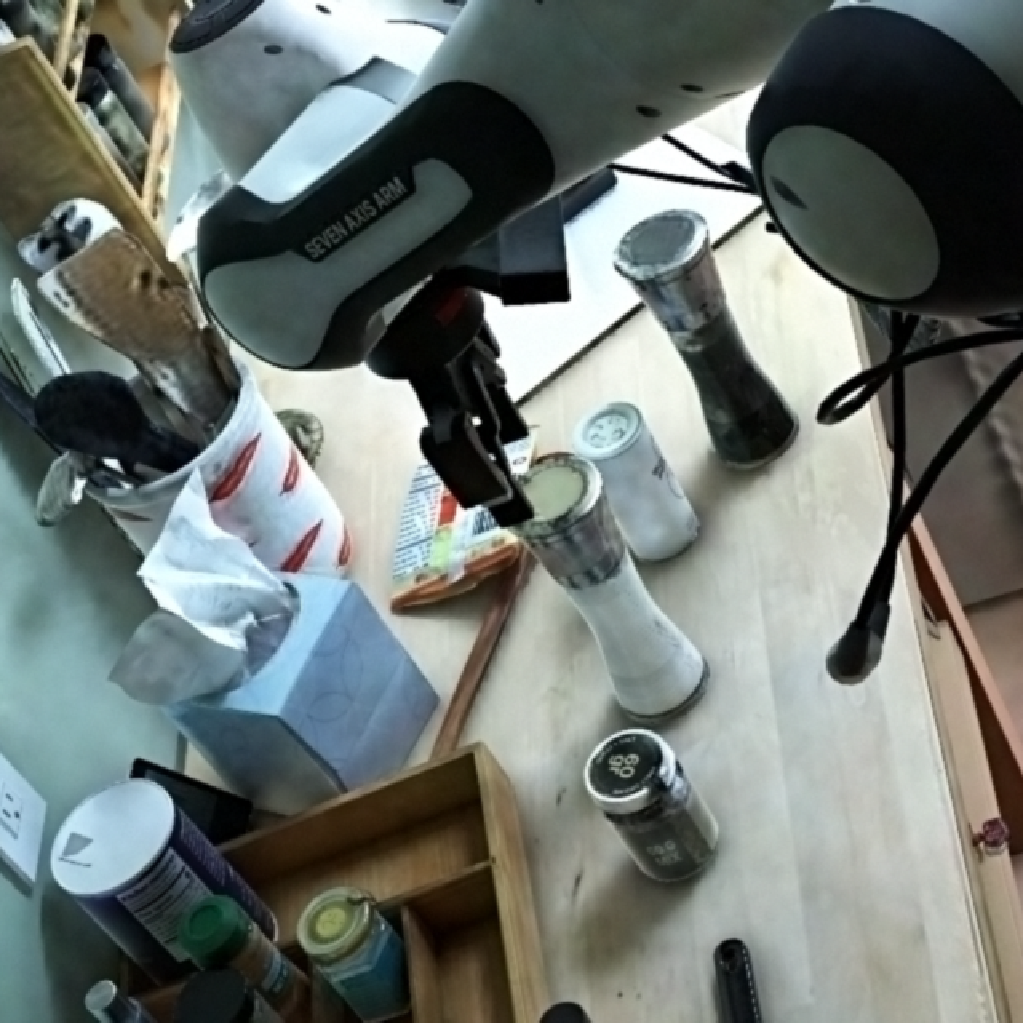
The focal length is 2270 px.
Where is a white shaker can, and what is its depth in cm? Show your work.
Position in the image: (630, 461)
Opposite edges: (595, 409), (676, 557)
Apparent size = sqrt((676 - 595)^2 + (557 - 409)^2) = 169 px
Real size: about 12.0 cm
Distance = focal length * real size / apparent size = 2270 * 12.0 / 169 = 161.2 cm
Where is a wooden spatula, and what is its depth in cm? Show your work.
Position in the image: (138, 299)
Opposite edges: (76, 252), (228, 405)
Apparent size = sqrt((228 - 76)^2 + (405 - 252)^2) = 216 px
Real size: about 14.9 cm
Distance = focal length * real size / apparent size = 2270 * 14.9 / 216 = 156.6 cm
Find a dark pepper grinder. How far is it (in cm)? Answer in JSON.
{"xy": [704, 342], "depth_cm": 150.4}
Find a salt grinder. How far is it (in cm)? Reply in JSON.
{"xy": [641, 675], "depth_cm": 142.9}
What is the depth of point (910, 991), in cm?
124.6
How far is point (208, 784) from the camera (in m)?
1.597
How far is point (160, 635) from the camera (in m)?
1.405
